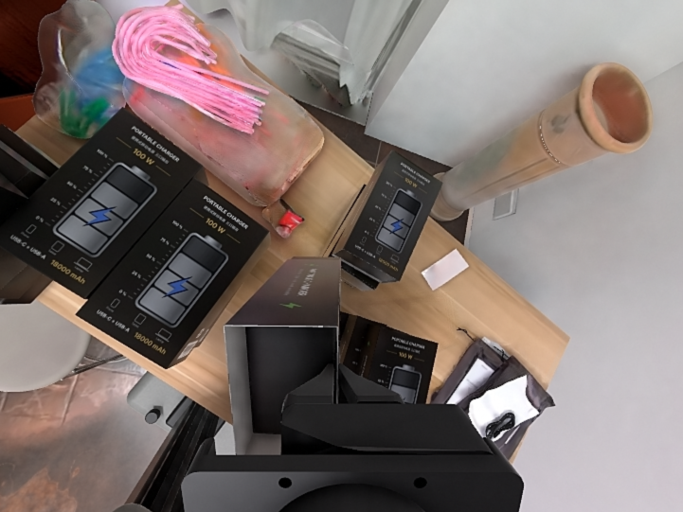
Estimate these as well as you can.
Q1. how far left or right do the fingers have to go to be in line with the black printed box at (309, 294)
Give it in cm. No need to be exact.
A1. 2 cm to the left

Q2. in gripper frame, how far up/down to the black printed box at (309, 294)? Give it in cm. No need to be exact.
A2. 5 cm up

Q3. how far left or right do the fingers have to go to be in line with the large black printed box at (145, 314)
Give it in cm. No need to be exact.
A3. 19 cm to the left

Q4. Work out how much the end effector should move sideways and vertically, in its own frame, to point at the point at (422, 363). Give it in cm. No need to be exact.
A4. 14 cm to the right, 12 cm down

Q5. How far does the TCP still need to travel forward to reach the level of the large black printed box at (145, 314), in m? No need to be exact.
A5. ~0.10 m

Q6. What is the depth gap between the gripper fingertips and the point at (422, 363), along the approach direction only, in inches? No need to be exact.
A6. ~8 in

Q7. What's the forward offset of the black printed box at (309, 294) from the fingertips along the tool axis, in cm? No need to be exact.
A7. ~2 cm

